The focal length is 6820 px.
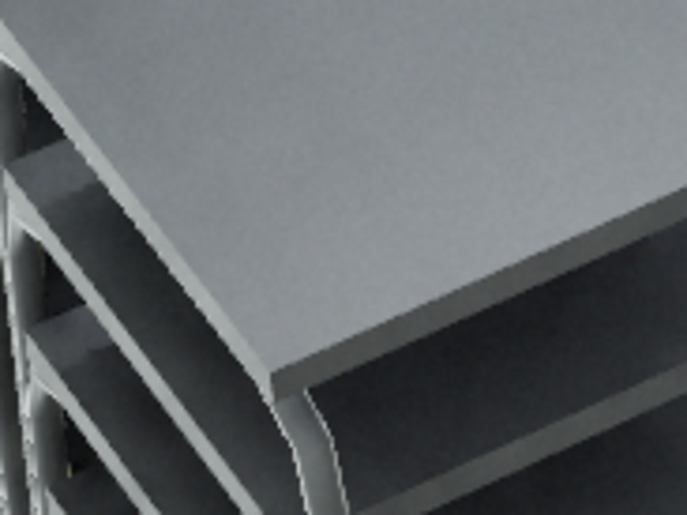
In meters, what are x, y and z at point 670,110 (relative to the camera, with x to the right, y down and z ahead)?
(0.116, -0.052, 2.413)

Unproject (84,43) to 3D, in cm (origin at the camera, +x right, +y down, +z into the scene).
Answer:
(-9.3, -7.7, 245.3)

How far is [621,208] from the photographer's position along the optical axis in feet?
7.812

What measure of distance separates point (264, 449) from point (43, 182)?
0.526ft

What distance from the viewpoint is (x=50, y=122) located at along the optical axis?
105.52 inches

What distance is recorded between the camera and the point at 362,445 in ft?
7.982

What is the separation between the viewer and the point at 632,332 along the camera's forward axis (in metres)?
2.463

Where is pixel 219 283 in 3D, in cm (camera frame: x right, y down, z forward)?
(-4.3, 0.9, 236.7)

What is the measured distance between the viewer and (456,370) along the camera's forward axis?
8.055 feet

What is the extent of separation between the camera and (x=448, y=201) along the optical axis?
94.03 inches

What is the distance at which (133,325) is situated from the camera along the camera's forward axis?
2.479 meters

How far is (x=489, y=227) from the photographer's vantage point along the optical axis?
237.8cm

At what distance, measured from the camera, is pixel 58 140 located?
267.3cm
